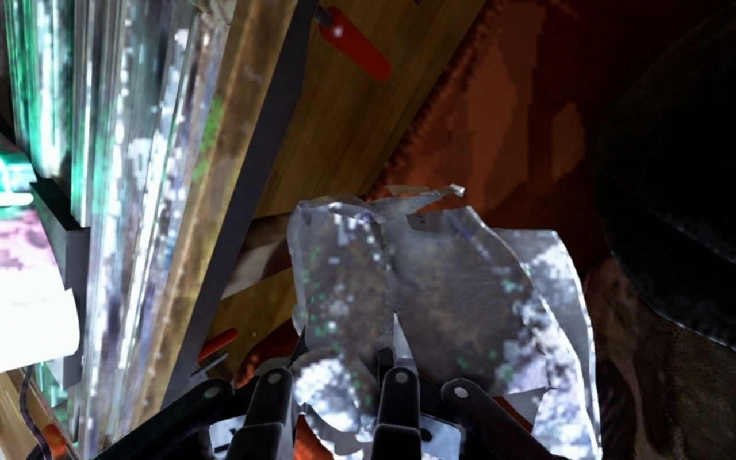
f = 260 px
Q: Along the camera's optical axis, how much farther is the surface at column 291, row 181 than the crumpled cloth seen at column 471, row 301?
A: About 0.987 metres further away.
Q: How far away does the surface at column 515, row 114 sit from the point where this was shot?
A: Depth: 0.315 metres.
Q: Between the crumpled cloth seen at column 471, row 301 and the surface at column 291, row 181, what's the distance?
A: roughly 1.080 metres
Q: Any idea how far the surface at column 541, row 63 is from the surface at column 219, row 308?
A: Somewhere around 1.738 metres.
